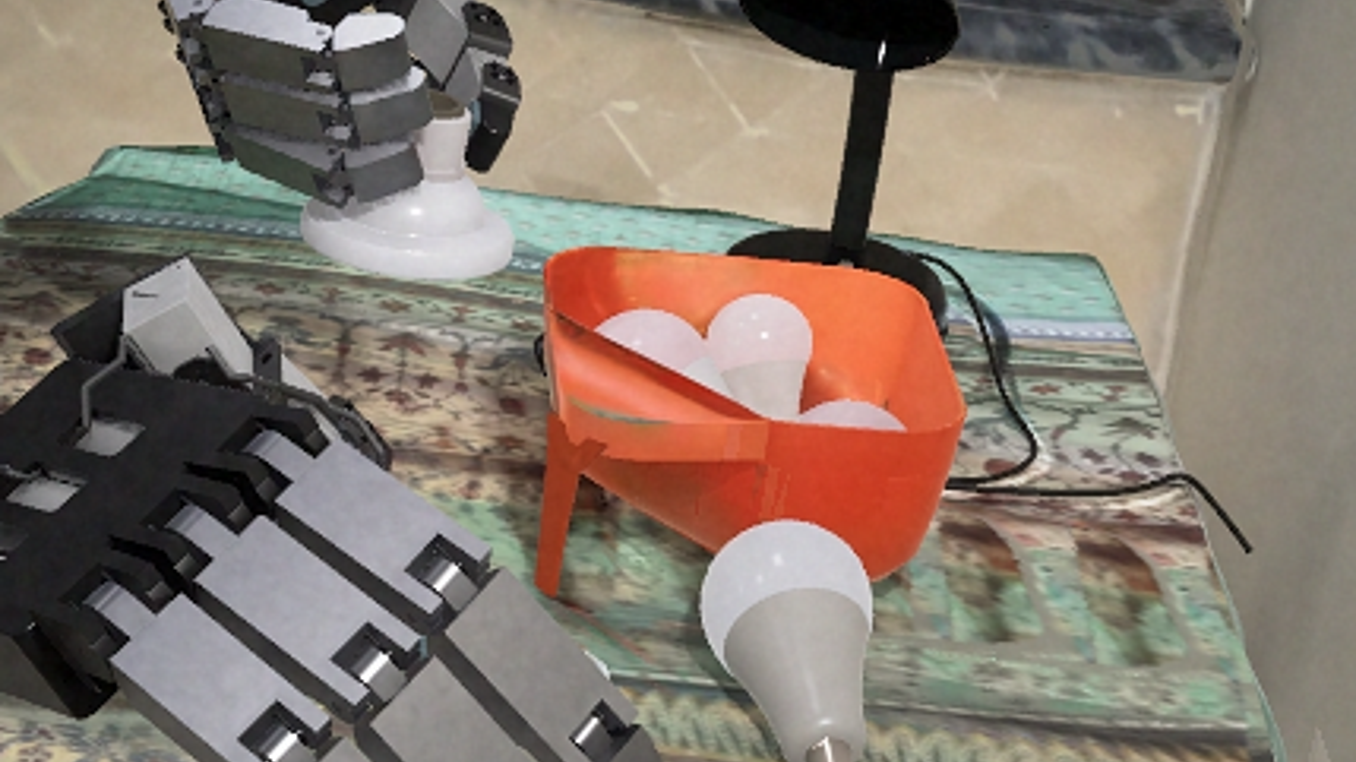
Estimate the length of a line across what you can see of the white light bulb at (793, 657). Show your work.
Actual size ≈ 7.4 cm
Opposite edges: (718, 657), (865, 657)
Apparent size = 865 − 718 = 147 px
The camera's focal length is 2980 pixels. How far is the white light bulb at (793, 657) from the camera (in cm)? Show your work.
Depth = focal length × actual size ÷ apparent size = 2980 × 7.4 ÷ 147 = 150.0 cm
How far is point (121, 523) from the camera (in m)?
0.825
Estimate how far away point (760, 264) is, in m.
1.701
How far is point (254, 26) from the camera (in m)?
1.262
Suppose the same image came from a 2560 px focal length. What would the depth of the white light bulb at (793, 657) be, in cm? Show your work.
Depth = focal length × actual size ÷ apparent size = 2560 × 7.4 ÷ 147 = 128.9 cm
